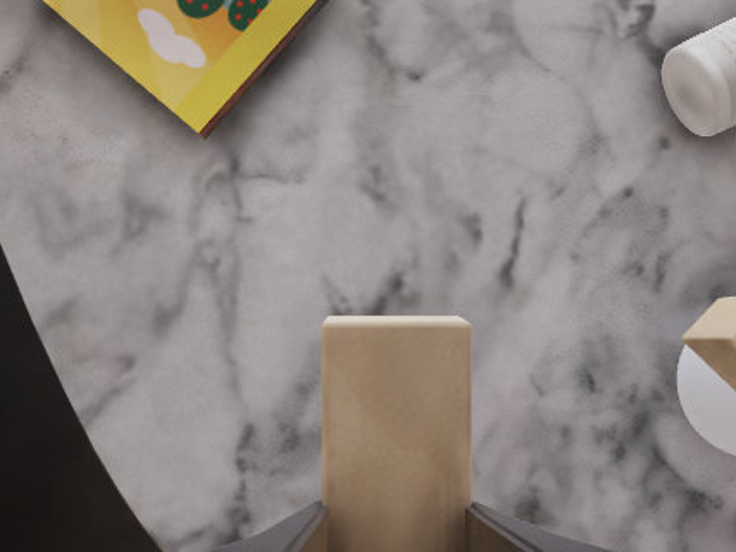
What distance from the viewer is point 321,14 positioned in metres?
0.233

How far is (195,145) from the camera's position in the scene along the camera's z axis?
0.752 ft

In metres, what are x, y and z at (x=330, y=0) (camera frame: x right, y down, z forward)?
(-0.012, -0.089, 0.233)

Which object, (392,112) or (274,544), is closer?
(274,544)

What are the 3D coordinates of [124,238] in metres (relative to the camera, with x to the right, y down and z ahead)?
(-0.077, -0.012, 0.227)

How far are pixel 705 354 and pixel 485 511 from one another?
87 mm

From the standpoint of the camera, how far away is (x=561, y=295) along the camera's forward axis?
0.224 m

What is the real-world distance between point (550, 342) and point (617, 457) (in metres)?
0.040

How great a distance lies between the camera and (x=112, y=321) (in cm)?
22.4

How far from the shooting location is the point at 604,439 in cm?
22.0

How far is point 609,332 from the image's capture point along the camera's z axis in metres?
0.223

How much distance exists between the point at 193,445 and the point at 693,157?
181 millimetres

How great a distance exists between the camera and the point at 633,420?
22.1 cm

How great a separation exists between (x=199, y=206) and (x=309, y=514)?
14.3 cm

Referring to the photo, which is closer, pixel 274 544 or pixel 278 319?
pixel 274 544

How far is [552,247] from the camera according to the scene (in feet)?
0.740

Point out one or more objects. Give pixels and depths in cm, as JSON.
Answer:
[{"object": "wooden block", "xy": [374, 380], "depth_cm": 11.8}]
